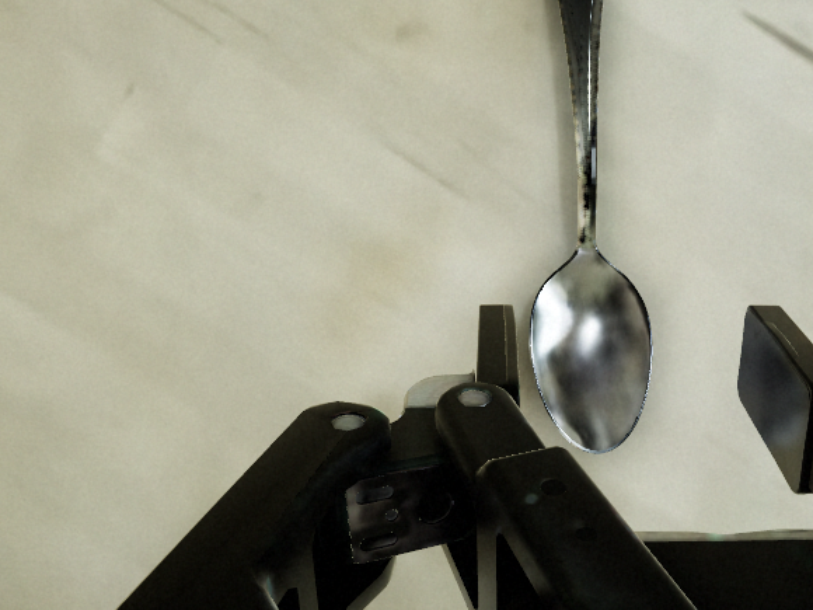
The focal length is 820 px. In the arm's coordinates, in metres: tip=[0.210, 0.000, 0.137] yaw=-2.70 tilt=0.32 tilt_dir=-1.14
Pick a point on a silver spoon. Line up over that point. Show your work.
Silver spoon: pixel (596, 341)
Where the gripper would land: (587, 312)
Error right in the image ≈ 0.002 m
Error up in the image ≈ -0.009 m
Image right, in the arm's axes = (cos(yaw), sin(yaw)) = (cos(-2.70), sin(-2.70)) = (-0.904, -0.427)
Image up, in the arm's axes = (-sin(yaw), cos(yaw)) = (0.427, -0.904)
Move = error right × image right + error up × image up = 0.002 × (-0.904, -0.427) + (-0.009) × (0.427, -0.904) = (-0.006, 0.007) m
Target = tip + move = (0.210, 0.000) + (-0.006, 0.007) = (0.204, 0.007) m
Length of the move = √((-0.006)² + 0.007²) = 0.009 m
Lined up to begin with (within 0.02 m)? 0.009 < 0.02, so yes
